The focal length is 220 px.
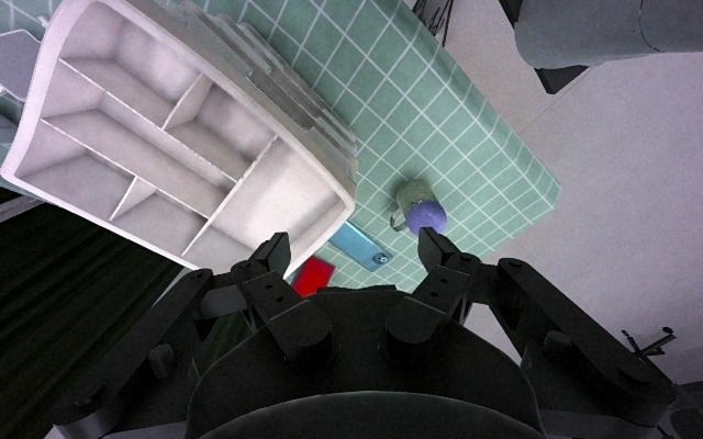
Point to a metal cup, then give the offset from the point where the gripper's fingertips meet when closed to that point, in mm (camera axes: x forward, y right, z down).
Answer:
(417, 187), offset (247, 117, -71)

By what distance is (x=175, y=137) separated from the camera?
16.1 cm

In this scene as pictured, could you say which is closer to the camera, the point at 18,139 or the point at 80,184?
the point at 18,139

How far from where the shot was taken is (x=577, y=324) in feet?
0.214

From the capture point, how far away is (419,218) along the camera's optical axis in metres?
0.350

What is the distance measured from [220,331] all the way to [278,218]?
24.31 inches

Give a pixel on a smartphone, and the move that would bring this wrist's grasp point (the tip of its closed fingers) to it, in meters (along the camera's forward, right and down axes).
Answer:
(372, 255), offset (0.373, 0.049, 0.071)

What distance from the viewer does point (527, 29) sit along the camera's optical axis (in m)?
0.279

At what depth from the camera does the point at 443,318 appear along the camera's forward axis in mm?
61

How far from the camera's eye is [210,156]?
0.175m

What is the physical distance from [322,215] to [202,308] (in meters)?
0.157

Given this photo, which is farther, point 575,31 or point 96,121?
point 575,31

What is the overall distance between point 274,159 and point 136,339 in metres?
0.169

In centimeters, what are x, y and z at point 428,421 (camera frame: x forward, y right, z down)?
(2.4, 0.8, 2.2)

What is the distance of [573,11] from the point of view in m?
0.228

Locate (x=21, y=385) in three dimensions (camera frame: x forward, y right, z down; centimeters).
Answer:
(45.6, -67.4, 34.0)

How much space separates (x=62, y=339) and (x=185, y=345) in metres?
0.808

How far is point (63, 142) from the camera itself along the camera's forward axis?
176mm

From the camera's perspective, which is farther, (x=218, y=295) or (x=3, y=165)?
(x=3, y=165)
